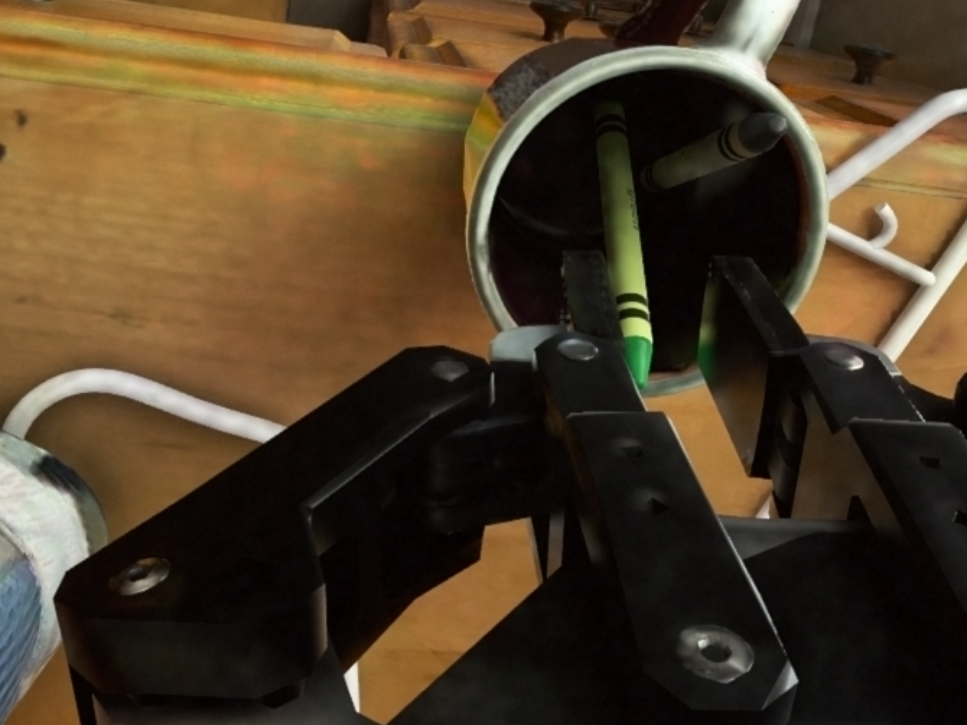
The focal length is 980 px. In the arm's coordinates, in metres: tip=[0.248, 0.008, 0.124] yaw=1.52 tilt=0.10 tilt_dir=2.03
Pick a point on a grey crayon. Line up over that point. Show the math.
Grey crayon: at (681, 163)
Spot straight below the gripper: (548, 165)
Gap right in the picture: about 0.026 m
Gap up in the picture: about 0.010 m
Picture right, in the arm's axes = (cos(yaw), sin(yaw)) = (cos(1.52), sin(1.52)) = (0.051, 0.999)
Picture up, in the arm's axes = (-sin(yaw), cos(yaw)) = (-0.999, 0.051)
Move = gap right * picture right + gap up * picture up = 0.026 * (0.051, 0.999) + 0.010 * (-0.999, 0.051) = (-0.009, 0.026) m
Goal = tip + move = (0.248, 0.008) + (-0.009, 0.026) = (0.239, 0.034) m
Length of the move = sqrt((-0.009)^2 + 0.026^2) = 0.028 m
Lined up before the move (within 0.02 m)? 0.028 >= 0.02, so no
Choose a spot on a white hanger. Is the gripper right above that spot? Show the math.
White hanger: at (930, 280)
Spot straight below the gripper: (548, 165)
Gap right in the picture: about 0.121 m
Gap up in the picture: about -0.036 m
Picture right, in the arm's axes = (cos(yaw), sin(yaw)) = (cos(1.52), sin(1.52)) = (0.051, 0.999)
Picture up, in the arm's axes = (-sin(yaw), cos(yaw)) = (-0.999, 0.051)
Move = gap right * picture right + gap up * picture up = 0.121 * (0.051, 0.999) + (-0.036) * (-0.999, 0.051) = (0.042, 0.119) m
Goal = tip + move = (0.248, 0.008) + (0.042, 0.119) = (0.290, 0.127) m
Length of the move = sqrt(0.042^2 + 0.119^2) = 0.126 m
Lined up (within 0.02 m)? 0.126 >= 0.02, so no
